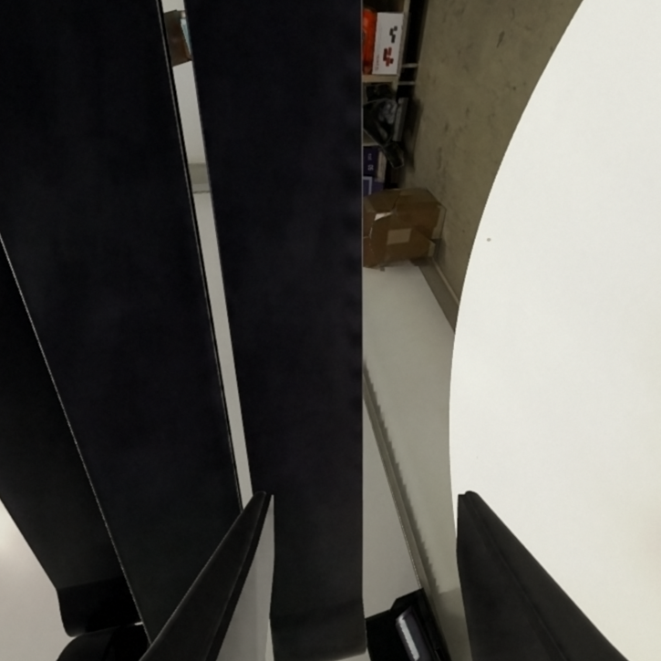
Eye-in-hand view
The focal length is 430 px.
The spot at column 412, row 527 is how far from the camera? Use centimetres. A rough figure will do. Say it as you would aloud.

one hundred thirty-two centimetres

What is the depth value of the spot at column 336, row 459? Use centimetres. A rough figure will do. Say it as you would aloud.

nine centimetres

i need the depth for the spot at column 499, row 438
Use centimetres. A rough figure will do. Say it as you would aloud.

thirty-seven centimetres

